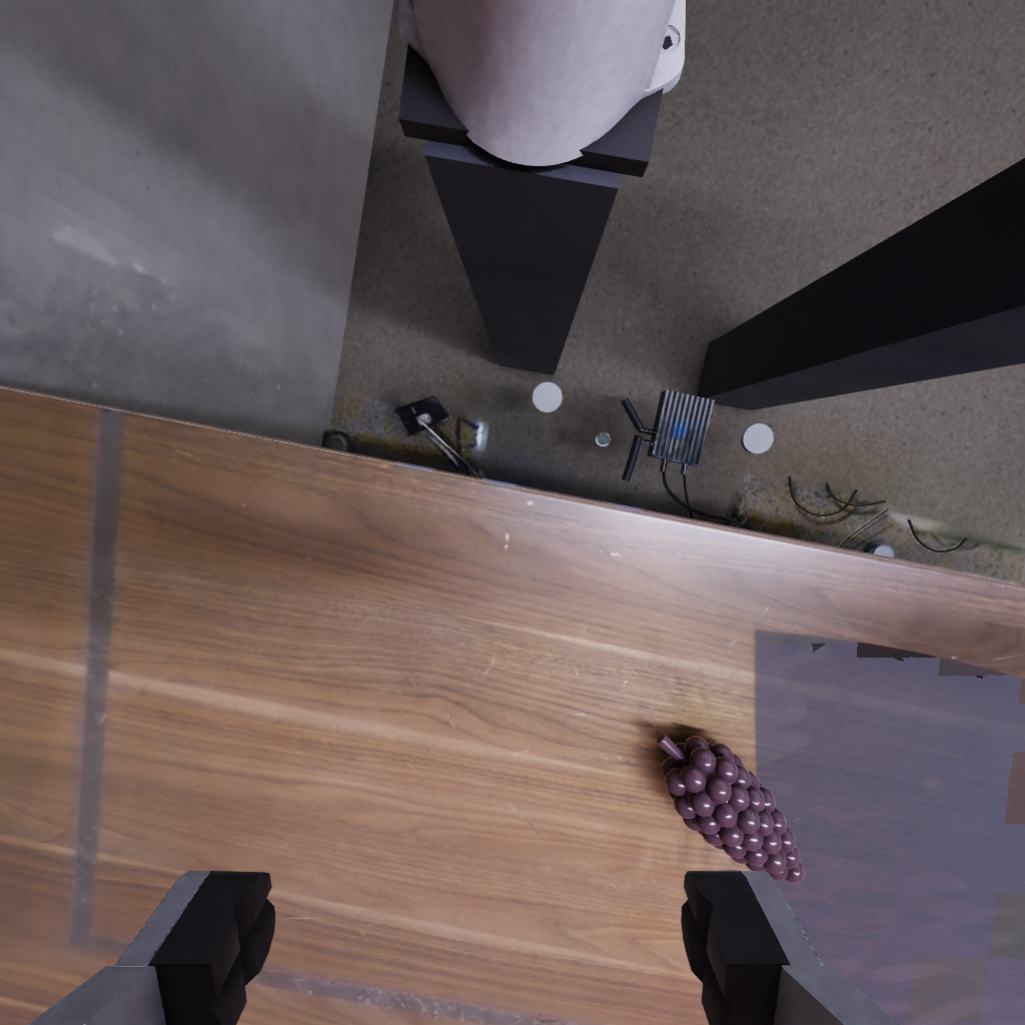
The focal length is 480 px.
true length of the toy grapes ... 14 centimeters
gripper opening for the toy grapes ... 6 centimeters
camera-to-toy grapes distance ... 33 centimeters
